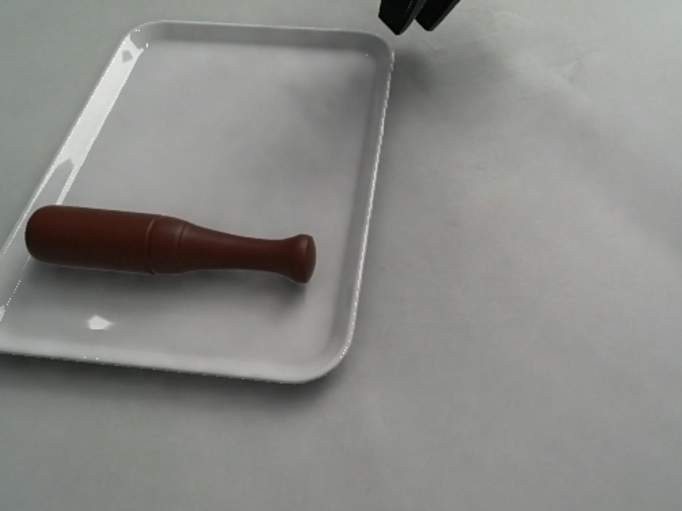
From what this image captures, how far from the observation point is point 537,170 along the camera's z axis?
354mm

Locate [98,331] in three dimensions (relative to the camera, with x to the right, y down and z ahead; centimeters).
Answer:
(-11.9, 3.7, 30.4)

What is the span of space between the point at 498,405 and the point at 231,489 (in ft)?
0.403

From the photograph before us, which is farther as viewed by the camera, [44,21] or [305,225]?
[44,21]

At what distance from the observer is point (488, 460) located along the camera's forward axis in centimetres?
26.1

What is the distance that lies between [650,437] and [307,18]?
357mm

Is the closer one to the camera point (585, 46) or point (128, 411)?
point (128, 411)

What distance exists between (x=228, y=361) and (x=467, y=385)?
112 millimetres

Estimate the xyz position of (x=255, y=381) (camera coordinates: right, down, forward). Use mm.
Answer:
(-40, 59, 289)

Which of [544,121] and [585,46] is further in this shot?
[585,46]

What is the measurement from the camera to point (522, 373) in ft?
0.928

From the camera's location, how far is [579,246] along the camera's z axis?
322 mm

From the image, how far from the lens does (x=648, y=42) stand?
416 millimetres

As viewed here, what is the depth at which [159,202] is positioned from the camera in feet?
1.141

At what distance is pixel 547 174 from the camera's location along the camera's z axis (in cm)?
35.2

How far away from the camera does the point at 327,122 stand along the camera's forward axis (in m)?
0.379

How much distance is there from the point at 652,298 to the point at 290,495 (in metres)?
0.200

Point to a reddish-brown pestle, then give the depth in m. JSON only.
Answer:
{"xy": [171, 239], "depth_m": 0.297}
